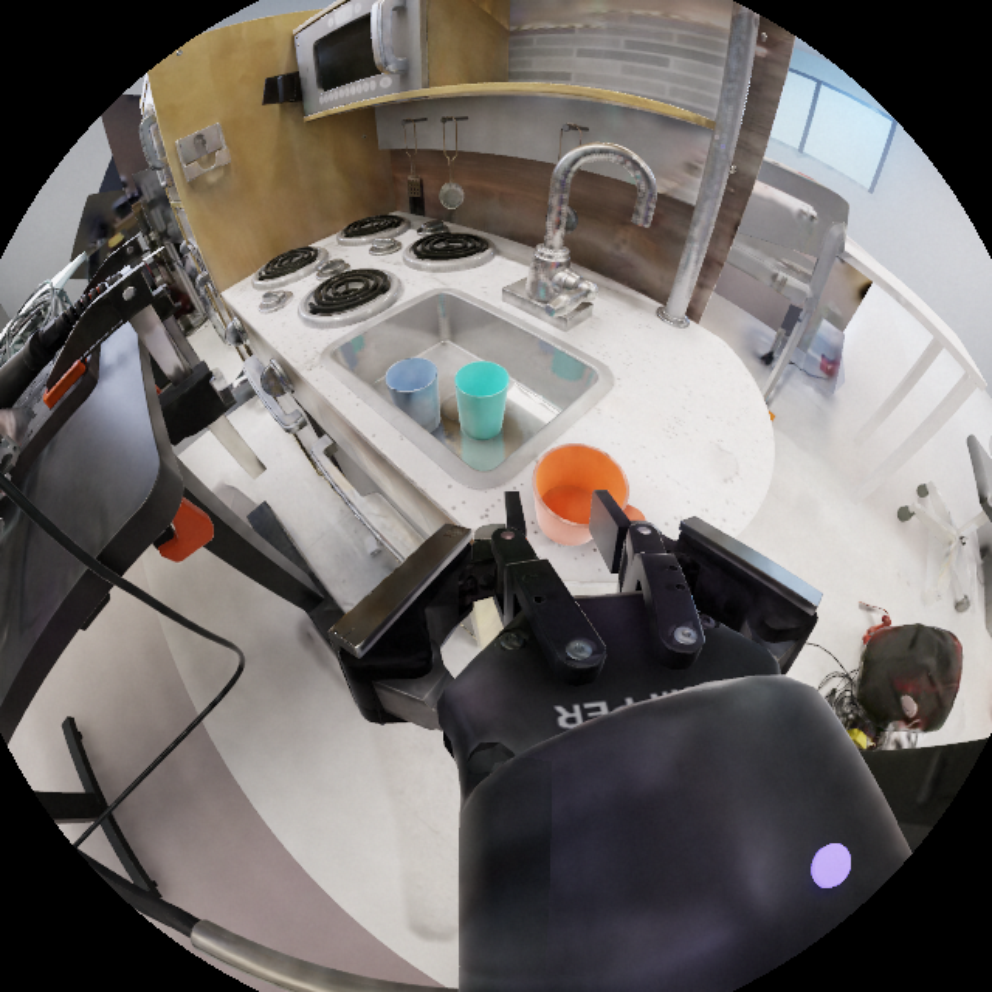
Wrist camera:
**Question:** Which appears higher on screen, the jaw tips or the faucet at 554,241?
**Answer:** the faucet at 554,241

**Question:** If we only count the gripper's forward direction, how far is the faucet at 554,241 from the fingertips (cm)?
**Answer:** 22.8 centimetres

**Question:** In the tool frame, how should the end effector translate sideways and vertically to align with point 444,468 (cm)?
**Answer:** 6.1 centimetres left, 2.0 centimetres down

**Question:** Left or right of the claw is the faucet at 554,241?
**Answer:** right

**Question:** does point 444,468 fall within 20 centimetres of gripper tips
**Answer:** yes

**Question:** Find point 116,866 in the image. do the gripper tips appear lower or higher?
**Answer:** higher

